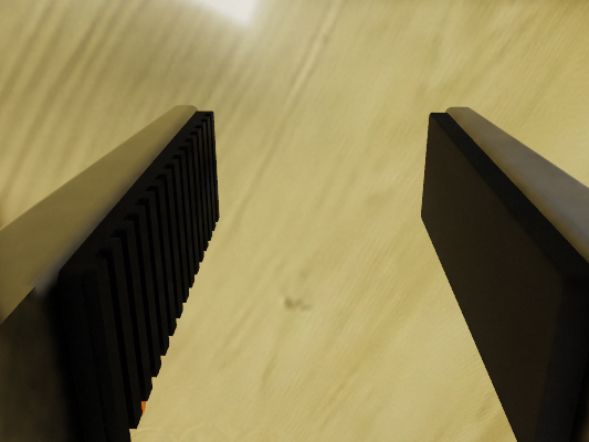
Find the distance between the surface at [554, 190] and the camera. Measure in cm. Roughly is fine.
roughly 6 cm
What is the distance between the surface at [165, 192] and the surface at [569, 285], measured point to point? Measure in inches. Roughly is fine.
roughly 2 in
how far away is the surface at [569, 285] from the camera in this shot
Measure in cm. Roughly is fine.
roughly 5 cm
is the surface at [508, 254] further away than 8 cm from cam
no
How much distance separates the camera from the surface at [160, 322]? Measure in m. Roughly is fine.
roughly 0.07 m
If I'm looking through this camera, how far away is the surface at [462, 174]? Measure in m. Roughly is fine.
roughly 0.08 m
